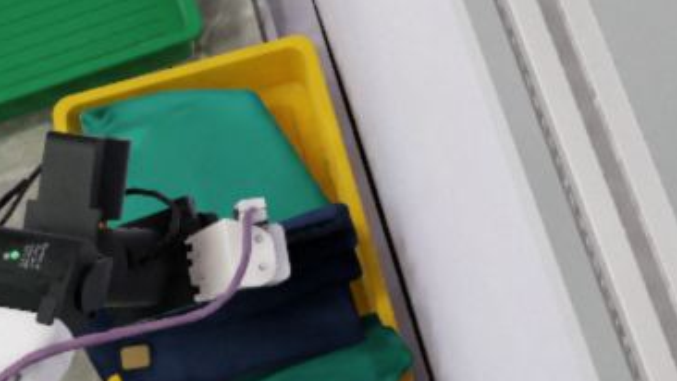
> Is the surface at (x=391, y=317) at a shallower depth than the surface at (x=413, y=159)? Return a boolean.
false
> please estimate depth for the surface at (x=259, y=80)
about 1.62m
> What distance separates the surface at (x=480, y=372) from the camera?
about 0.98m
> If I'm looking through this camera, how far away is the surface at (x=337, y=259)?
about 1.48m
